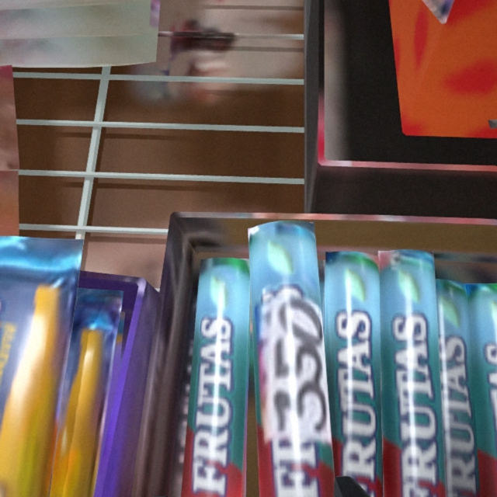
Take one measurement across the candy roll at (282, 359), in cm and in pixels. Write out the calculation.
True size ≈ 2.0 cm
Edge pixels: (254, 361), (325, 357)
Size in pixels = √((325 - 254)² + (361 - 357)²) = 71 px
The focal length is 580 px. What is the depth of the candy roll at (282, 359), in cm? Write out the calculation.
Distance from the camera = focal length × true size / size in pixels = 580 × 2.0 / 71 = 16.3 cm
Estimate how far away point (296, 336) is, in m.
0.15
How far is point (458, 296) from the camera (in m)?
0.19
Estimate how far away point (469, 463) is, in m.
0.17
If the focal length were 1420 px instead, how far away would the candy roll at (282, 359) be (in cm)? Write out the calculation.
Distance from the camera = focal length × true size / size in pixels = 1420 × 2.0 / 71 = 40.0 cm
